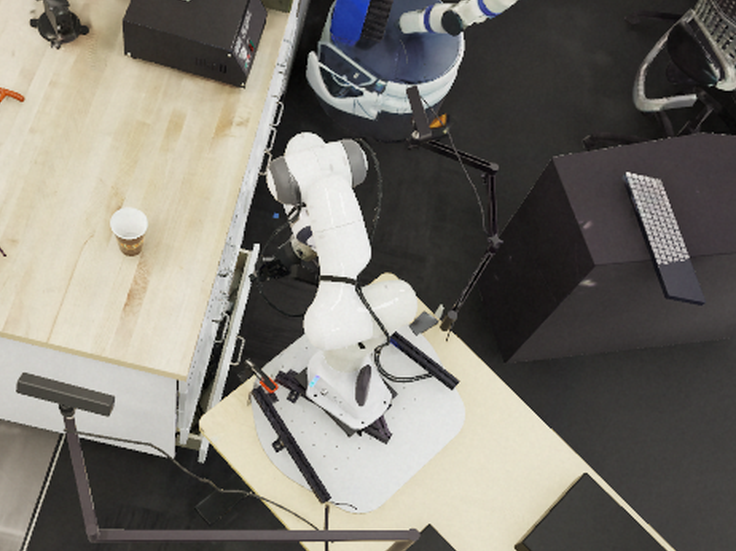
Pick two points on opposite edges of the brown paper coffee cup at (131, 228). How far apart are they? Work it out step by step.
Real size ≈ 11.1 cm
Endpoints: (123, 208), (140, 251)
Size in pixels = √((140 − 123)² + (251 − 208)²) = 46 px
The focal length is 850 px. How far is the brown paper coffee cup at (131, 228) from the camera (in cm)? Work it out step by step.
Distance = focal length × real size / size in pixels = 850 × 11.1 / 46 = 205.1 cm
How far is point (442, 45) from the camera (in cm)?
331.1
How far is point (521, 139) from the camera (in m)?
3.672
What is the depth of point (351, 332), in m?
1.771
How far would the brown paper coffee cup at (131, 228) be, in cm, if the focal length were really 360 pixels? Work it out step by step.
Distance = focal length × real size / size in pixels = 360 × 11.1 / 46 = 86.9 cm
